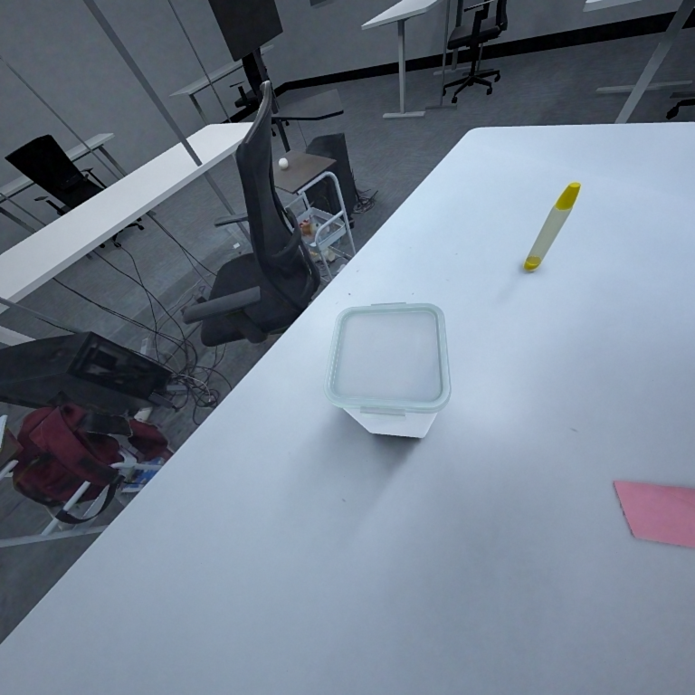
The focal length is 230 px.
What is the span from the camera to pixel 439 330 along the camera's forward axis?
0.191 meters

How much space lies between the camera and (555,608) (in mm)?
217

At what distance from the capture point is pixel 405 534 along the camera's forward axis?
270 millimetres

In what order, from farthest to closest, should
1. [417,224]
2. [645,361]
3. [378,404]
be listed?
[417,224], [645,361], [378,404]

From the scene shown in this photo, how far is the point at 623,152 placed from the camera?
1.655 ft

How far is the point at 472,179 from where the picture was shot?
587 mm

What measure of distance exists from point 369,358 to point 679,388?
0.394m

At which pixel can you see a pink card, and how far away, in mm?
(653, 517), 230 mm

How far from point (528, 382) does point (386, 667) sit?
0.355m

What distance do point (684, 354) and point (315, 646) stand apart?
562 mm

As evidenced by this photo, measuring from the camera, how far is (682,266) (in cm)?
35.0

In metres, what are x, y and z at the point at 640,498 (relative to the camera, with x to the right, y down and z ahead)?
(0.306, 0.157, 0.239)

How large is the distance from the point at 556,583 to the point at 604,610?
1.42 inches

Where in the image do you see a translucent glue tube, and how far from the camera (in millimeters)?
[550, 232], 345 millimeters

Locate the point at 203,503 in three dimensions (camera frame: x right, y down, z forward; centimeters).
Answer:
(-21.7, 23.5, 34.3)

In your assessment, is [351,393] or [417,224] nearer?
[351,393]

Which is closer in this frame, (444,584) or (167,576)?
(444,584)

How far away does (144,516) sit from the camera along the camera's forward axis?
1.164 feet

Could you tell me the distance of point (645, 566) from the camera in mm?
217
